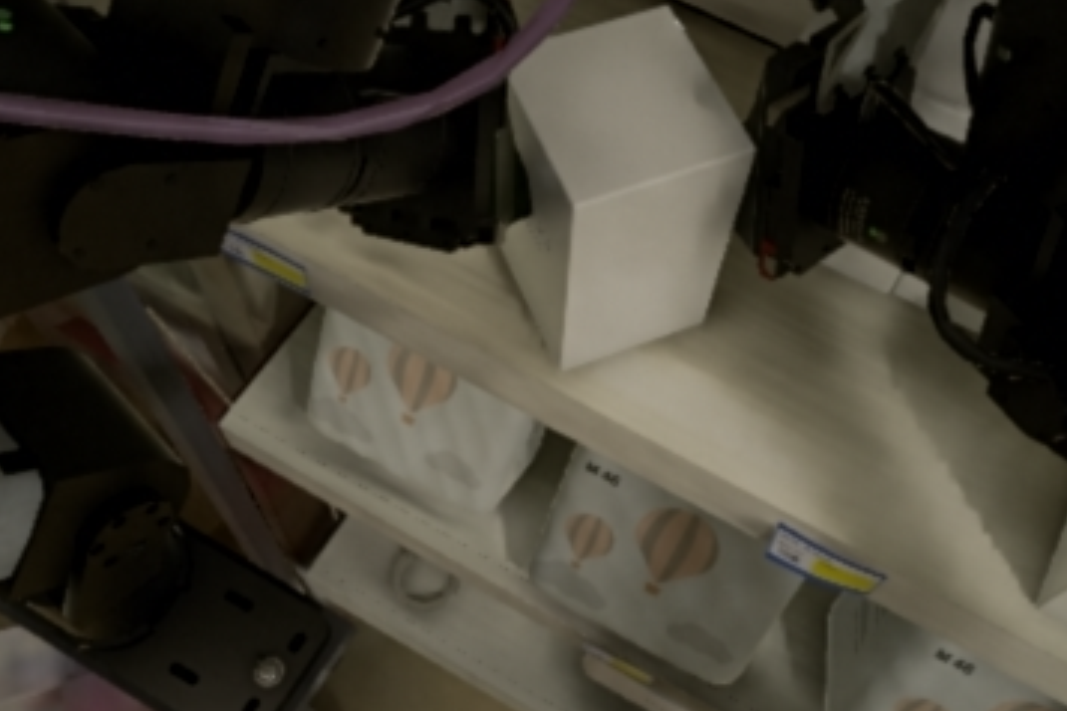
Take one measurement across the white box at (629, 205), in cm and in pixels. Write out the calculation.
True span ≈ 17.0 cm
Opposite edges: (569, 33), (674, 331)
Apparent span = √((674 − 569)² + (331 − 33)²) = 316 px
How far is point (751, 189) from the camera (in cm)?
48.4
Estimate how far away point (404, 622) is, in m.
1.44
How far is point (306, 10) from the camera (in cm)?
30.0
